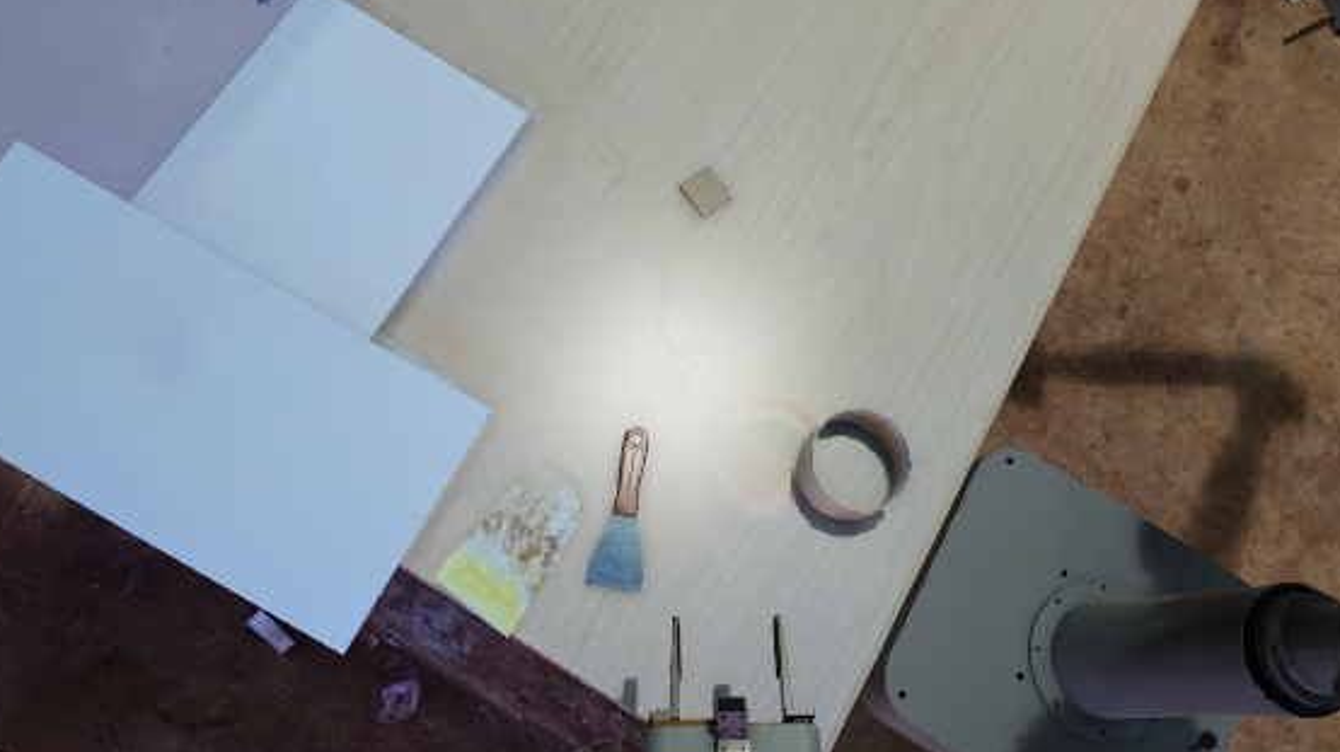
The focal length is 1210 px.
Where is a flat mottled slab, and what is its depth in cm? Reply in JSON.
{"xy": [509, 545], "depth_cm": 129.0}
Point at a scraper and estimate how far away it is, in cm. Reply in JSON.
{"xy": [615, 564], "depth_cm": 129.7}
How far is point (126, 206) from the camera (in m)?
1.305
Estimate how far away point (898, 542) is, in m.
1.358
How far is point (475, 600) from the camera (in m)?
1.267
